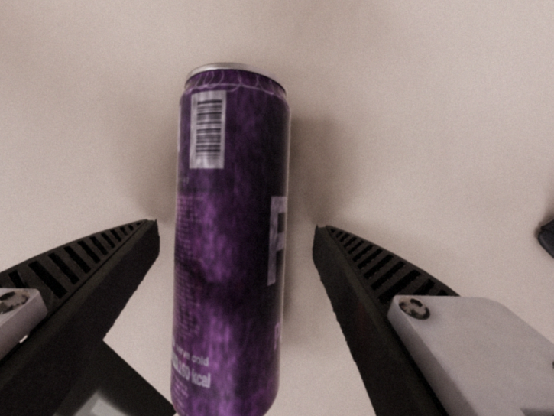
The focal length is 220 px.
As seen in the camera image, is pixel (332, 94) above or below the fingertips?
Above

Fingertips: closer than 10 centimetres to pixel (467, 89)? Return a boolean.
False

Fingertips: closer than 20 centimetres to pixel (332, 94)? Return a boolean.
True

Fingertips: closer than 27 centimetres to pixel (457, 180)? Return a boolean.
True

